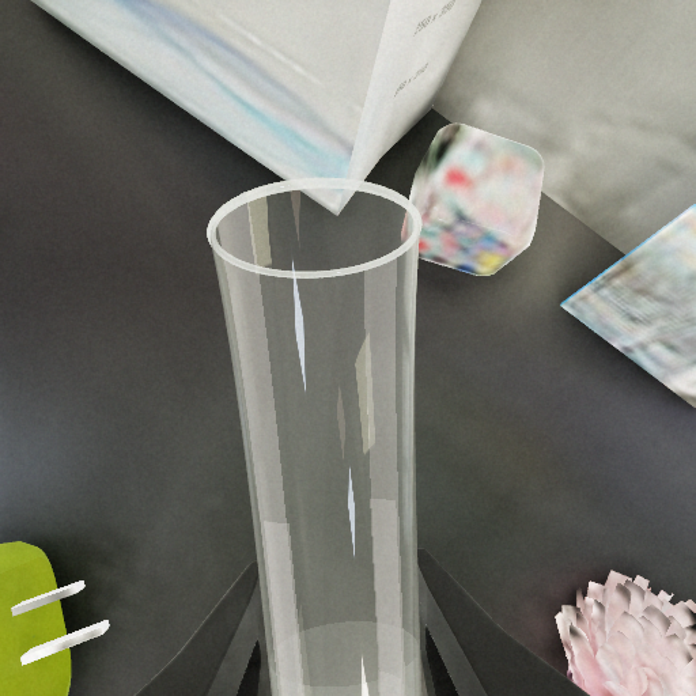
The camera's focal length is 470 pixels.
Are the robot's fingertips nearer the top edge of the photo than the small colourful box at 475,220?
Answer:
no
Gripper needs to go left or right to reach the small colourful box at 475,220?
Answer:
right
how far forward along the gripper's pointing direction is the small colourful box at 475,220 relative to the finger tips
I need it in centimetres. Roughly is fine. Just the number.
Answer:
10
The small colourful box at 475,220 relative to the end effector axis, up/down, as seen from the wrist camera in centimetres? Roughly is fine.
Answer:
up: 7
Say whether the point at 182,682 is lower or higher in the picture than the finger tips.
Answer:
lower
